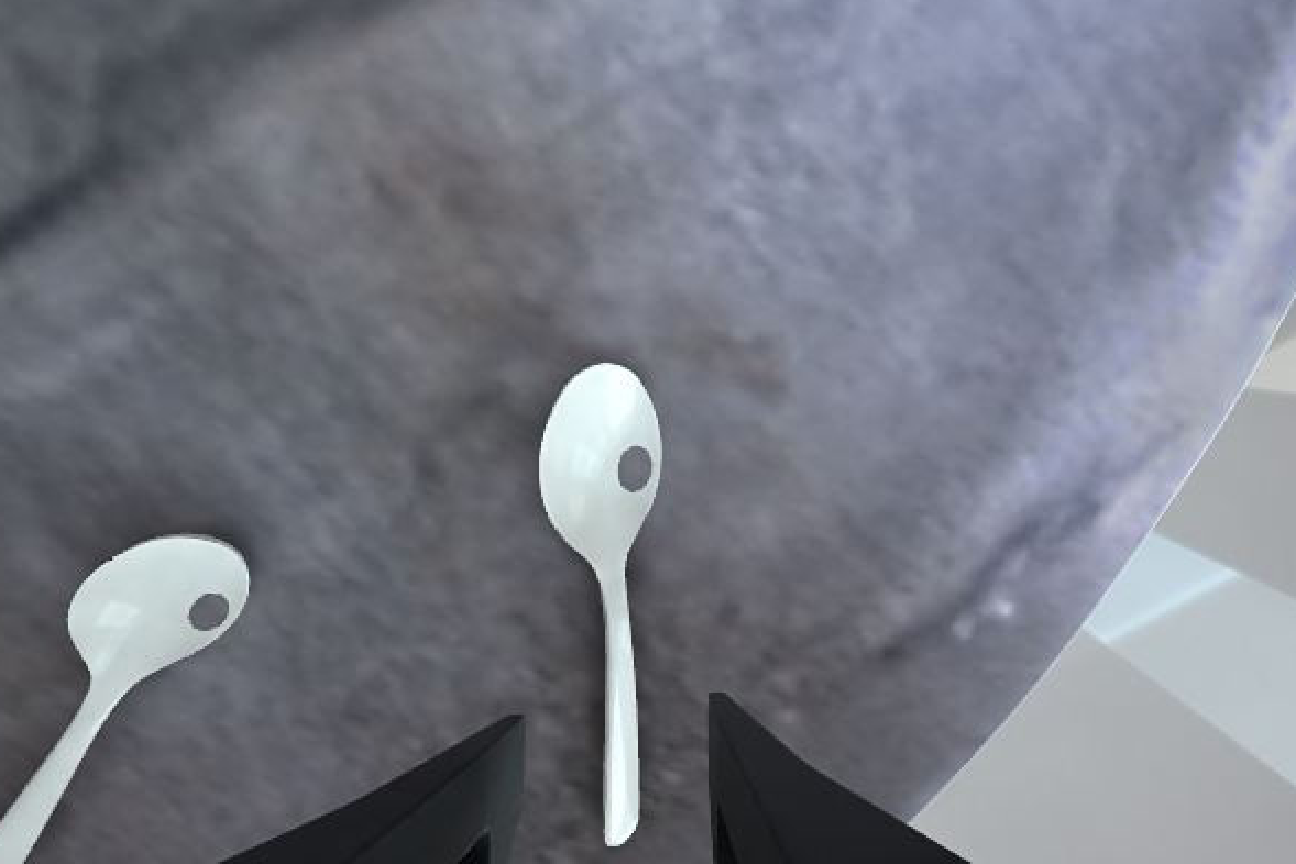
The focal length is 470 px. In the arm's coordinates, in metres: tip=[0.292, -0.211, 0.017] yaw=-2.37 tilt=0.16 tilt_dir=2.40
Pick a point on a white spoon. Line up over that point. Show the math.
White spoon: pixel (584, 423)
Where the gripper would land: (639, 556)
Offset right in the image ~ -0.014 m
Offset up in the image ~ 0.042 m
Image right, in the arm's axes = (cos(yaw), sin(yaw)) = (cos(-2.37), sin(-2.37)) = (-0.717, -0.697)
Image up, in the arm's axes = (-sin(yaw), cos(yaw)) = (0.697, -0.717)
Move = offset right * image right + offset up * image up = -0.014 * (-0.717, -0.697) + 0.042 * (0.697, -0.717) = (0.039, -0.020) m
New position = tip + move = (0.292, -0.211) + (0.039, -0.020) = (0.331, -0.231) m
Length of the move = sqrt(0.039**2 + (-0.020)**2) = 0.044 m
Lined up before moving (within 0.02 m)? 0.044 >= 0.02, so no
